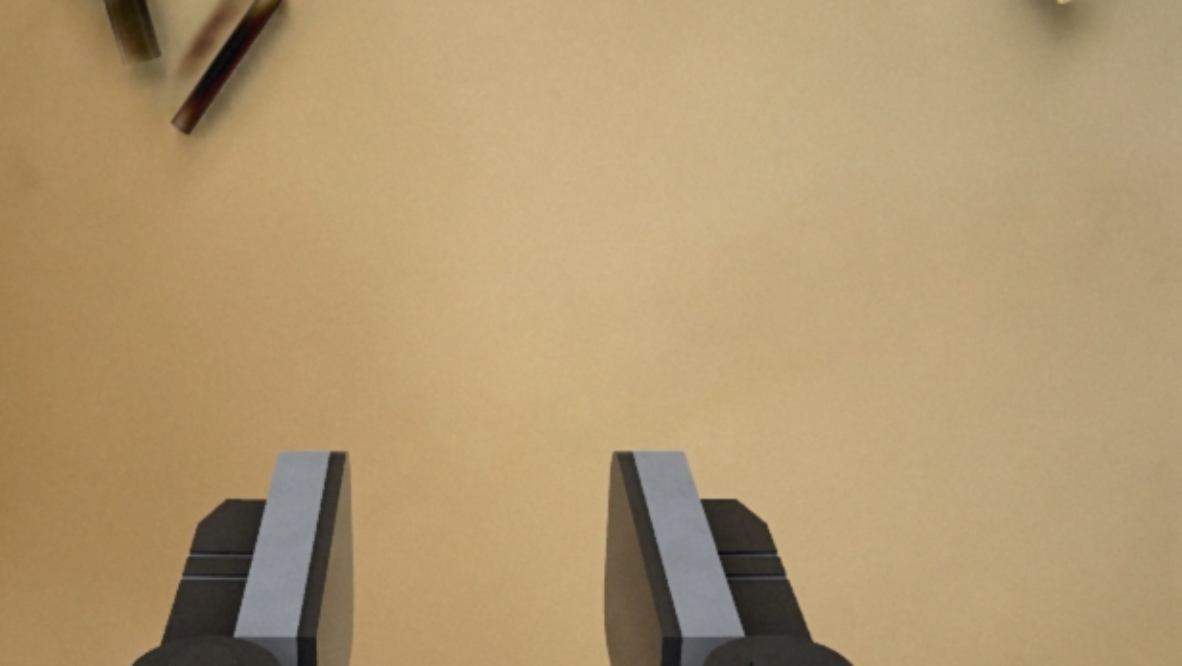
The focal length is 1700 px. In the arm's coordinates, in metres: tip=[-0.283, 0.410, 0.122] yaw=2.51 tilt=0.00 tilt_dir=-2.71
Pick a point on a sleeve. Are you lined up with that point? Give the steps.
Sleeve: at (127, 35)
Going straight down, the gripper lands at: (463, 134)
Offset right in the picture ≈ -0.058 m
Offset up in the picture ≈ 0.020 m
Picture right, in the arm's axes = (cos(yaw), sin(yaw)) = (cos(2.51), sin(2.51)) = (-0.807, 0.590)
Picture up, in the arm's axes = (-sin(yaw), cos(yaw)) = (-0.590, -0.807)
Move = offset right × picture right + offset up × picture up = -0.058 × (-0.807, 0.590) + 0.020 × (-0.590, -0.807) = (0.035, -0.050) m
Target = tip + move = (-0.283, 0.410) + (0.035, -0.050) = (-0.248, 0.360) m
Distance to move = √(0.035² + (-0.050)²) = 0.061 m
Lined up (within 0.02 m)? 0.061 ≥ 0.02, so no
